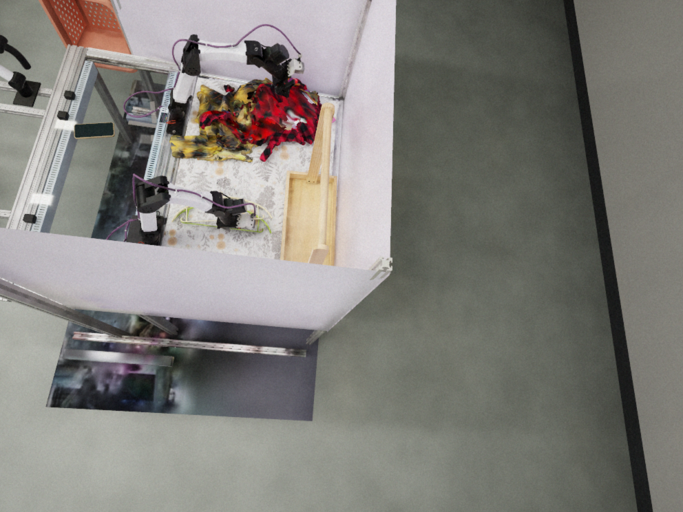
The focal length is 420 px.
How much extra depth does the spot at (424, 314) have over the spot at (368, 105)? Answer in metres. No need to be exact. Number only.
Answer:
1.3
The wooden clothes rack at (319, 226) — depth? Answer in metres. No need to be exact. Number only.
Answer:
1.3
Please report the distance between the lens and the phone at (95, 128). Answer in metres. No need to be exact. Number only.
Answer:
1.9
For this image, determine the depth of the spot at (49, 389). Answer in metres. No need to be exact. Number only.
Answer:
2.2
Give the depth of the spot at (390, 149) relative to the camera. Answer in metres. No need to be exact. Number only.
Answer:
1.1
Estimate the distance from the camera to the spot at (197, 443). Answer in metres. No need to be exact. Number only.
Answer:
2.2
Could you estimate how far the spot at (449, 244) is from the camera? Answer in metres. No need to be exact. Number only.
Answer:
2.9
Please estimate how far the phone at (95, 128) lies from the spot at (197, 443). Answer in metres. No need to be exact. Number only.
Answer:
1.7
